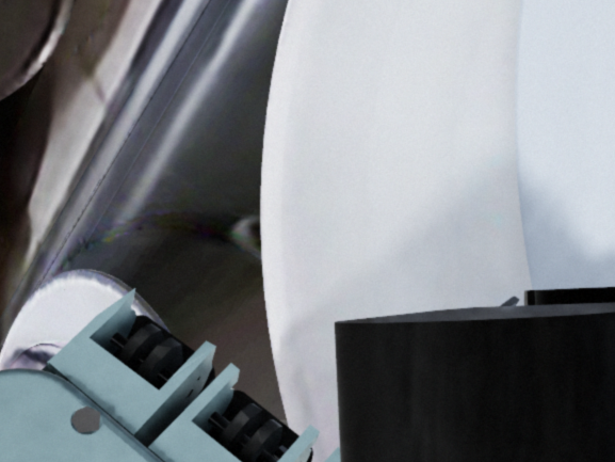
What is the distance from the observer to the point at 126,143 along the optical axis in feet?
1.34

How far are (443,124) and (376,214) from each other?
3.4 cm

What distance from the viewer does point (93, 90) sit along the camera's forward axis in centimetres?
43.1

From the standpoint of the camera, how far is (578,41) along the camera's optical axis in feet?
0.97

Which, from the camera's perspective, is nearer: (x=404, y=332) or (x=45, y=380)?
(x=404, y=332)

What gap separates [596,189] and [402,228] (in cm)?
5.8

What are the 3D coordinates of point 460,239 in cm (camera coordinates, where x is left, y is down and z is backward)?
(-4.7, 0.3, -33.5)

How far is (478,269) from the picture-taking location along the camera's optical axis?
335mm

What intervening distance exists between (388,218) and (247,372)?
0.25 m

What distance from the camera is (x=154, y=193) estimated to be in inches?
16.58

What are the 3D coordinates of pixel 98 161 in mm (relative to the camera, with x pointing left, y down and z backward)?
(80, -27, -423)

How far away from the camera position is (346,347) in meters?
0.04

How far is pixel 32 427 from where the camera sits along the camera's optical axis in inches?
7.48

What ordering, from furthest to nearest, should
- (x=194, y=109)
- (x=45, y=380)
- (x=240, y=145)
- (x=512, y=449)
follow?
(x=240, y=145) → (x=194, y=109) → (x=45, y=380) → (x=512, y=449)

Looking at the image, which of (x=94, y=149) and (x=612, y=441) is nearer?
(x=612, y=441)

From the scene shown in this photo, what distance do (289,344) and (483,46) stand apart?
4.09 inches

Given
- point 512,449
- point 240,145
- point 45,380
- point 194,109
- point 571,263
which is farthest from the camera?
point 240,145

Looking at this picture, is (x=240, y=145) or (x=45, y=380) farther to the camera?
(x=240, y=145)

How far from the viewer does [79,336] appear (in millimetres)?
204

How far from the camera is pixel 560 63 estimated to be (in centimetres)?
30.6

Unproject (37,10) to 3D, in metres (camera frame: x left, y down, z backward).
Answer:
(0.091, -0.075, -0.374)

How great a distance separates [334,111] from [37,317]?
16.0cm

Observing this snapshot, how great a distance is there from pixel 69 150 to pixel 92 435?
27.3cm
